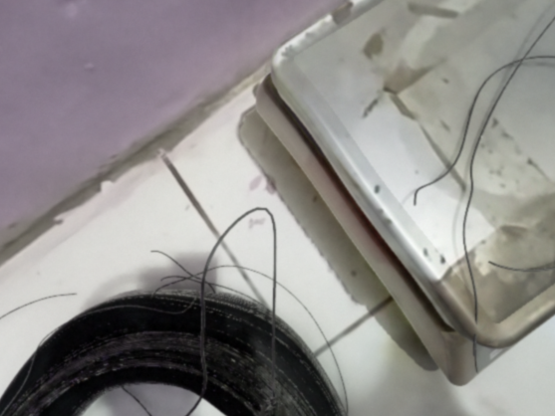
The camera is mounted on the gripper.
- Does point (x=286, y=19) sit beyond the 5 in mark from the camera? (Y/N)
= Y
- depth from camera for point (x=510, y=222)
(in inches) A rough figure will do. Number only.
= 7
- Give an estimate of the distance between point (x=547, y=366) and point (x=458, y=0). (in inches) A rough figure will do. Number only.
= 14
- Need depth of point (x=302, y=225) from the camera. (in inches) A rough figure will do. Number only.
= 12
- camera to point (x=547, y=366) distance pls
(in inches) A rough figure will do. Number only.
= 11
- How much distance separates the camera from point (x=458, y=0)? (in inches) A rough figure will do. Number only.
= 7
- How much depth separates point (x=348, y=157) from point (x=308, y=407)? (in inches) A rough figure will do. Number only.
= 2
